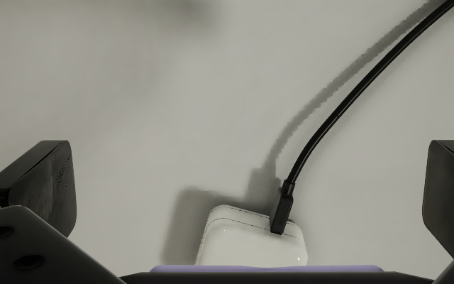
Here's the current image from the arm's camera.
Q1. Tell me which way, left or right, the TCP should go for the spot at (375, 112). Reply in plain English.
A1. In this image, the spot at (375, 112) sits on the gripper's right.

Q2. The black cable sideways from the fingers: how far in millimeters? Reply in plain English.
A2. The side-to-side move that centers the gripper on the black cable is 29 millimeters to the right.

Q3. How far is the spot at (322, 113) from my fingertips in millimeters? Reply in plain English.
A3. The spot at (322, 113) is located 96 millimeters from the end effector's fingertips.

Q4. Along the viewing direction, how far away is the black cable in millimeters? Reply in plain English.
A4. The estimated depth of the black cable from the camera is 217 millimeters.

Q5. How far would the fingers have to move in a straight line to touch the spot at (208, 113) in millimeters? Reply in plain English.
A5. The distance separating the spot at (208, 113) from the fingertips is 91 millimeters.

